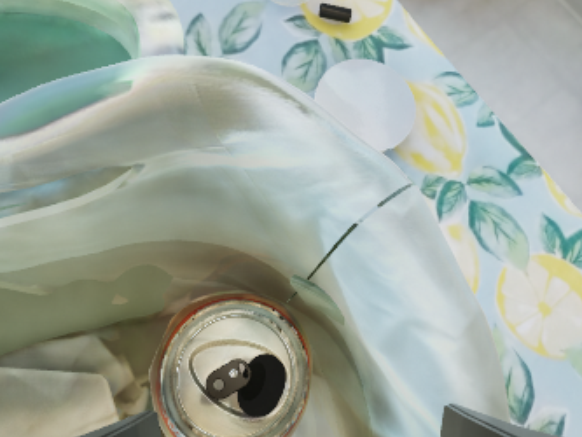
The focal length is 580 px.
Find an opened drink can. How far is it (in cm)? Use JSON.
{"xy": [236, 359], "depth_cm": 21.4}
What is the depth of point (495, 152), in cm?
45.5
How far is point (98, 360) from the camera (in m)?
0.312
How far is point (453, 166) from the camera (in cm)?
44.3
